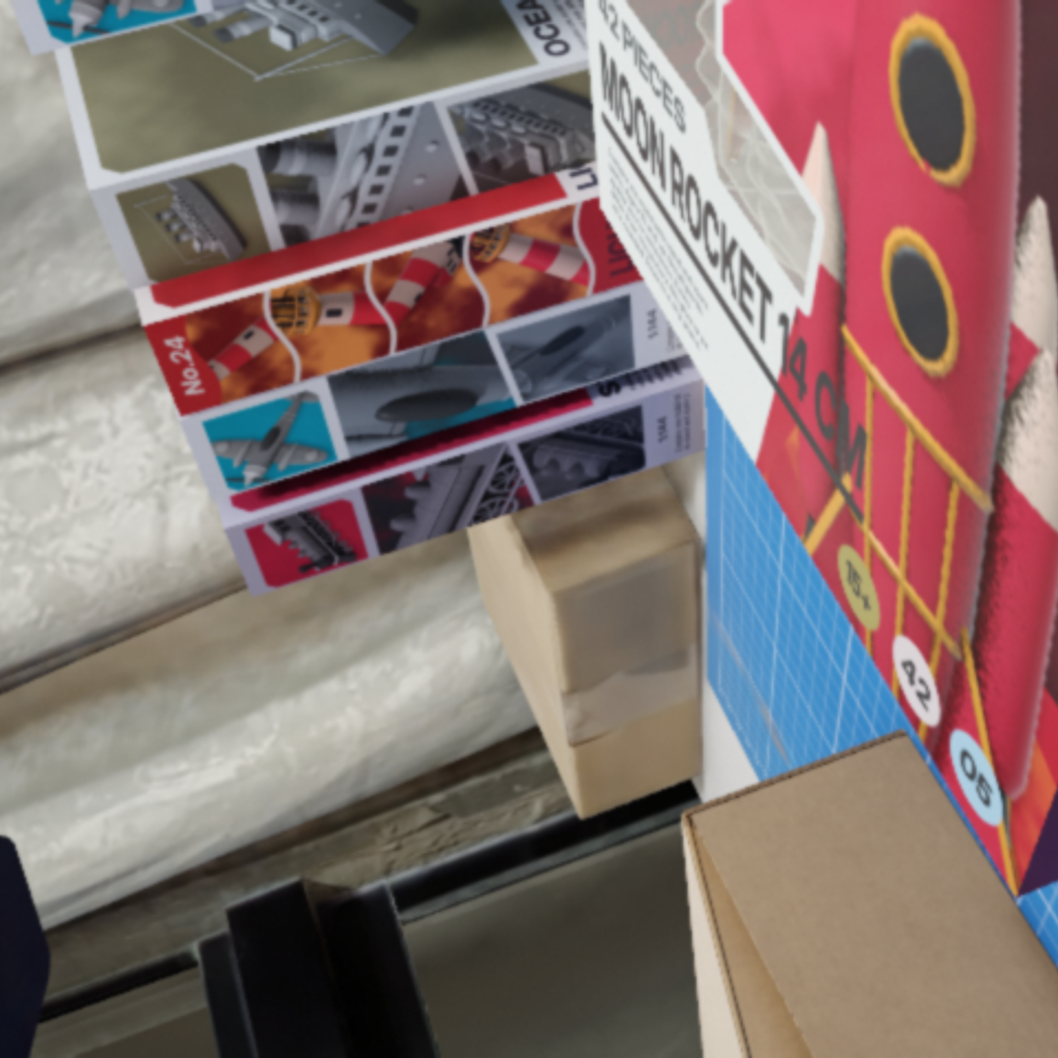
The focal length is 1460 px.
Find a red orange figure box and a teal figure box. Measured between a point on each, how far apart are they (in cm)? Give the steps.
Red orange figure box: at (351, 296), depth ≈ 45.7 cm
Teal figure box: at (457, 364), depth ≈ 49.4 cm
Gap across the image ≈ 3.4 cm
Depth gap = 49.4 − 45.7 = 3.7 cm
Distance = √(gap across the image² + depth gap²) = √(3.4² + 3.7²) = 5.0 cm
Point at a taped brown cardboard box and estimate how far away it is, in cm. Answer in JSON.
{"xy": [607, 607], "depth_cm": 62.3}
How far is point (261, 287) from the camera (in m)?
0.445
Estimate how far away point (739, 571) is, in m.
0.567
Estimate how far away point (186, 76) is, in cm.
45.1
